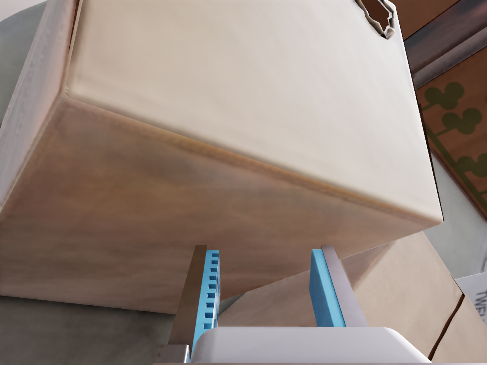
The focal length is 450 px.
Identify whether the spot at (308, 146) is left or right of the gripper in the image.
Right.

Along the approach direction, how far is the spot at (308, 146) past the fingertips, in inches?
Roughly 0.3 in.

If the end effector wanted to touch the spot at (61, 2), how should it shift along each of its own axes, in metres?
Left: 0.057 m / up: 0.079 m / forward: 0.014 m.

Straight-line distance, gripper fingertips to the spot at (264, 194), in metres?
Roughly 0.024 m.

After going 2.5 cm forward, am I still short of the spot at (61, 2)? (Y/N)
N.

